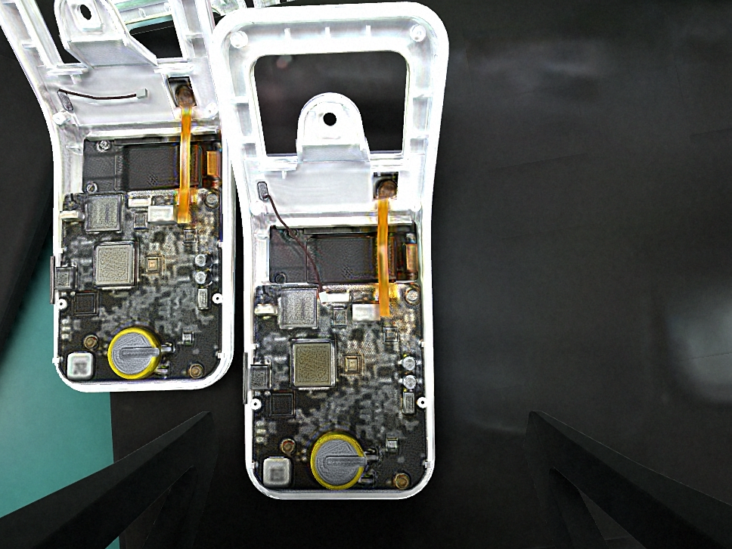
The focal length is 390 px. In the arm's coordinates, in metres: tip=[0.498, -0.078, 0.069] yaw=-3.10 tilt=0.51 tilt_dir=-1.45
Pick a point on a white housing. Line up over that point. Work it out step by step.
White housing: pixel (316, 268)
Where the gripper would land: (371, 404)
Error right in the picture ≈ -0.021 m
Error up in the picture ≈ 0.053 m
Picture right, in the arm's axes = (cos(yaw), sin(yaw)) = (cos(-3.10), sin(-3.10)) = (-0.999, -0.042)
Picture up, in the arm's axes = (-sin(yaw), cos(yaw)) = (0.042, -0.999)
Move = error right × picture right + error up × picture up = -0.021 × (-0.999, -0.042) + 0.053 × (0.042, -0.999) = (0.023, -0.052) m
Goal = tip + move = (0.498, -0.078) + (0.023, -0.052) = (0.521, -0.130) m
Distance to move = √(0.023² + (-0.052)²) = 0.057 m
Lined up to begin with (within 0.02 m)? 0.057 ≥ 0.02, so no
